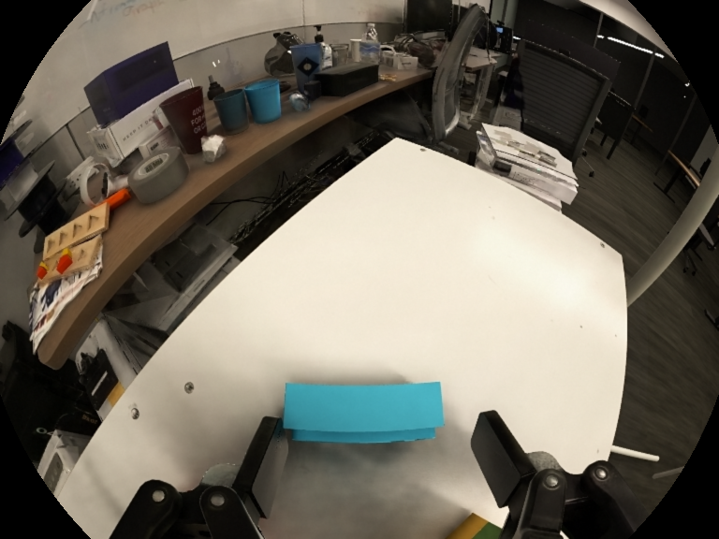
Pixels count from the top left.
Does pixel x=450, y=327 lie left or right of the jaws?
Right.

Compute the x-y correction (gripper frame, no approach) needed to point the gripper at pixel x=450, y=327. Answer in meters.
You'd move 0.045 meters right and 0.021 meters up.

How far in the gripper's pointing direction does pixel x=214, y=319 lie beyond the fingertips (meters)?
Still 0.051 meters.

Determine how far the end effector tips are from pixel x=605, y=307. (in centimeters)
20.5 centimeters, roughly.

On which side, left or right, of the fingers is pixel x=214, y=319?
left

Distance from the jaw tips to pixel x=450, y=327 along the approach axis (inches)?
Approximately 2.0 inches.

